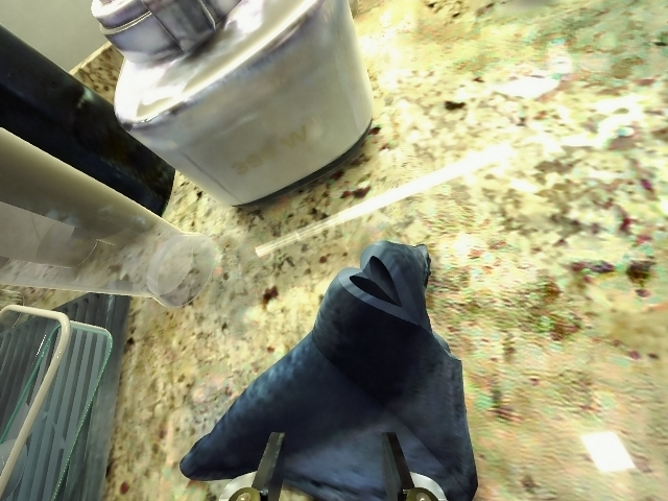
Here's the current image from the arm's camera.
The camera is separated from the surface at [375, 371] by 136mm.
The camera sees the clear plastic cup at [88, 232] at a depth of 171mm.
The actual distance between the clear plastic cup at [88, 232] and the surface at [665, 52] is close to 438mm.
Seen from the camera, the surface at [665, 52] lies at a depth of 181mm.
The surface at [270, 493] lies at roughly 100mm from the camera.
The surface at [221, 125] lies at roughly 170mm from the camera.
Taking depth into account, the surface at [375, 371] and the surface at [270, 493] are 69mm apart.
